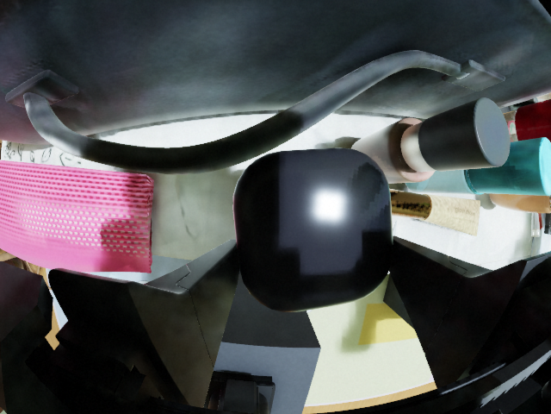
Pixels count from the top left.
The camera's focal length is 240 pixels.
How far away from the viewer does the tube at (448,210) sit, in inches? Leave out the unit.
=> 6.5
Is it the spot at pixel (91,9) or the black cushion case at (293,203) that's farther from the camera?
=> black cushion case at (293,203)
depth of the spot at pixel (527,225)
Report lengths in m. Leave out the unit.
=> 0.201
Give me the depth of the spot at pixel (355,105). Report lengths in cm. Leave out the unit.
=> 15.3
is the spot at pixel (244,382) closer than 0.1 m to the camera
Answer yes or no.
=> no
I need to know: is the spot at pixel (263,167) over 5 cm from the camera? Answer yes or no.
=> yes
